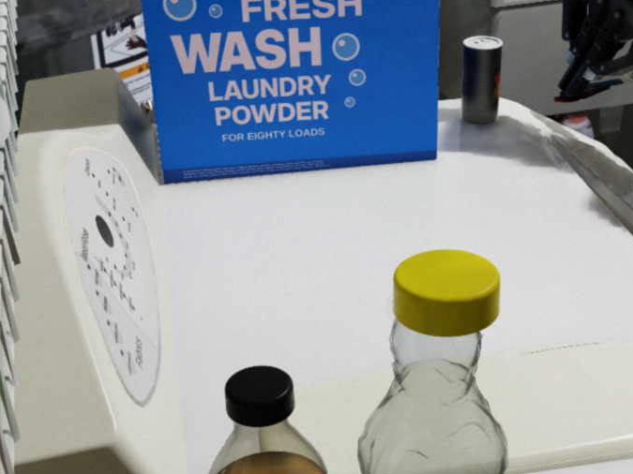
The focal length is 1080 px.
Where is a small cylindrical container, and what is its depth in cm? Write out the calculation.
Location: (472, 111)
Opposite edges: (479, 124), (483, 35)
Span in pixels = √((483 − 479)² + (124 − 35)²) = 89 px
Physical span ≈ 9.6 cm
Distance = focal length × physical span / span in pixels = 1080 × 9.6 / 89 = 116.5 cm
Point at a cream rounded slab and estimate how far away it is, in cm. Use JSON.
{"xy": [550, 412], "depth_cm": 73.5}
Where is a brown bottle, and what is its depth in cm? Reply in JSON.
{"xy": [255, 466], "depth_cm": 49.4}
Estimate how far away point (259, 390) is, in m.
0.486
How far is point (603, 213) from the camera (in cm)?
100.9
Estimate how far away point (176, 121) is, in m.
1.052
